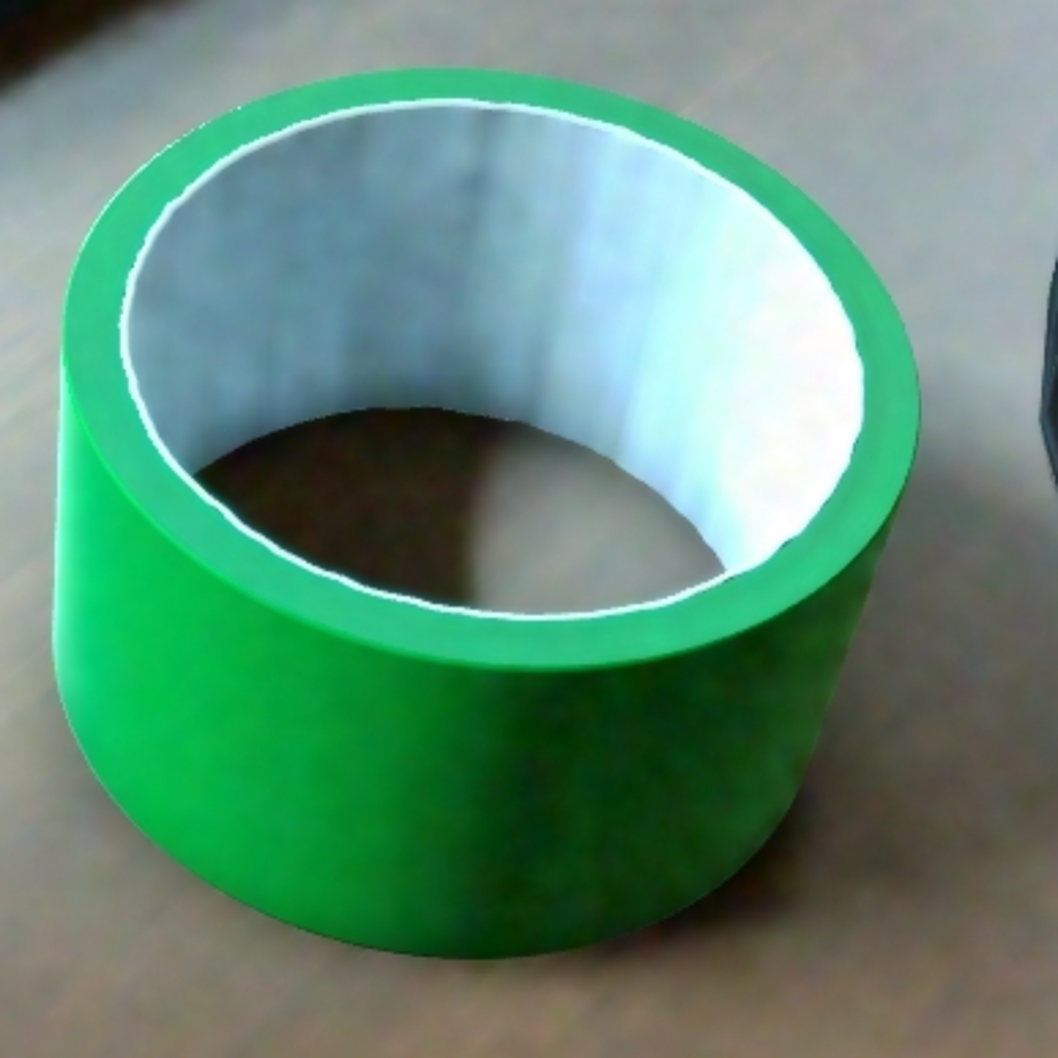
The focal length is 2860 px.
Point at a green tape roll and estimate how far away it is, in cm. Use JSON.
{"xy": [323, 753], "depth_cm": 28.4}
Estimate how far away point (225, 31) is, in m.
0.411
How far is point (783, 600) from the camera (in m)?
0.277
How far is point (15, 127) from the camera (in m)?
0.393
